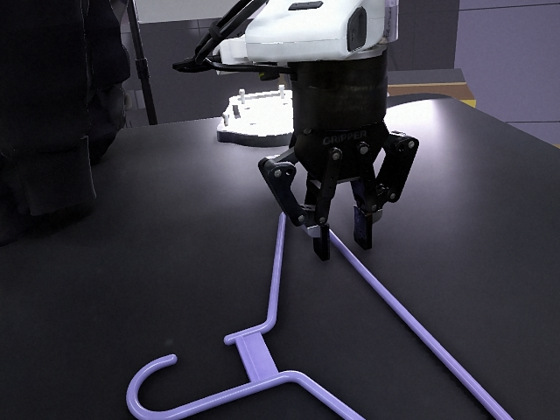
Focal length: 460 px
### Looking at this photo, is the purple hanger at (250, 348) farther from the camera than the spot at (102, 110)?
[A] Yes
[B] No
B

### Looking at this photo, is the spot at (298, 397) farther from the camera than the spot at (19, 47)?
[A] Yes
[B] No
B

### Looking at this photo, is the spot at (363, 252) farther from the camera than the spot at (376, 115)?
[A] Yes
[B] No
A

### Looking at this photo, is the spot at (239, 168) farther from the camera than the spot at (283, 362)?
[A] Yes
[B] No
A

